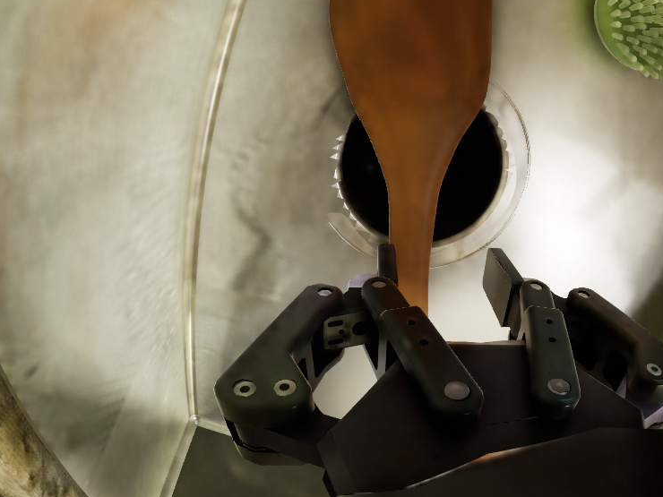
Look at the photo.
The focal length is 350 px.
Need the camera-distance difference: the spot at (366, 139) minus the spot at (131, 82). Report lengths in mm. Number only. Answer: 89
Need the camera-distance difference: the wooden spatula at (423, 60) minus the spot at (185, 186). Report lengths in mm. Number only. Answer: -27
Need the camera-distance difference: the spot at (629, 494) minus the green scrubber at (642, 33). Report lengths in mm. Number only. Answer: -74
